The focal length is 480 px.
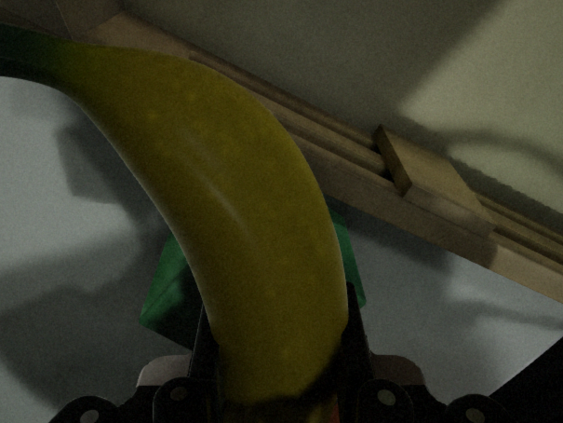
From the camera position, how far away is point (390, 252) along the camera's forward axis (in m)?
0.211

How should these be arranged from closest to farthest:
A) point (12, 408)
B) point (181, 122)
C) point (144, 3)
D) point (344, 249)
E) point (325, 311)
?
point (181, 122), point (325, 311), point (144, 3), point (344, 249), point (12, 408)

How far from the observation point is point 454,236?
0.143 metres

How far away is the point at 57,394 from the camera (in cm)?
25.4

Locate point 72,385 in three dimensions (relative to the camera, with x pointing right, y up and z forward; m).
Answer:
(-0.110, -0.091, 0.251)

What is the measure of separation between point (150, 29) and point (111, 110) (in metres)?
0.071

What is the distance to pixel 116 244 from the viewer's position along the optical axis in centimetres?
20.7

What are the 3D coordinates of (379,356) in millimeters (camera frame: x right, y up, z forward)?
(25, -37, 125)

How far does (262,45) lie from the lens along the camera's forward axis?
0.161 metres

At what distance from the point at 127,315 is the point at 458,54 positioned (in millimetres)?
179

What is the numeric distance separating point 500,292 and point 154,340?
166 millimetres

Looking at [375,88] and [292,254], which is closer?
[292,254]

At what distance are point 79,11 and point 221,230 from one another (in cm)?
7.0

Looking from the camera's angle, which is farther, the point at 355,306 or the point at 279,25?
the point at 279,25

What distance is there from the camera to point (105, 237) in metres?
0.205

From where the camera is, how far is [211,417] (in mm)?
123

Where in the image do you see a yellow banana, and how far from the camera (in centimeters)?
(287,316), 11.0 centimeters

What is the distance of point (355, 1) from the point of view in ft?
0.509
